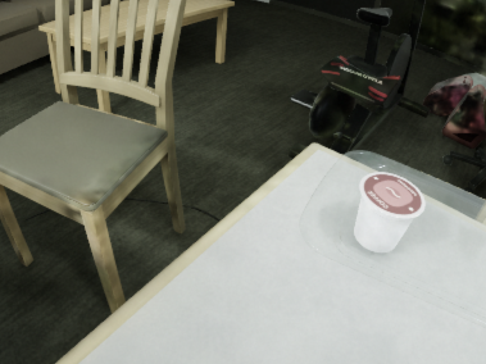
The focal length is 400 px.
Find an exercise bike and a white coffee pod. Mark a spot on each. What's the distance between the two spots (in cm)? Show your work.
Exercise bike: at (351, 71), depth ≈ 135.0 cm
White coffee pod: at (399, 208), depth ≈ 25.6 cm
Gap across the image ≈ 59.8 cm
Depth gap = 135.0 - 25.6 = 109.4 cm
Straight-line distance = √(gap across the image² + depth gap²) = √(59.8² + 109.4²) = 124.7 cm
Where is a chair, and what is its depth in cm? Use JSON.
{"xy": [62, 151], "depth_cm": 88.2}
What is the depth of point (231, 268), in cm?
27.1
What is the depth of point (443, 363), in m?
0.222
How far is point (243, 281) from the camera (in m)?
0.264
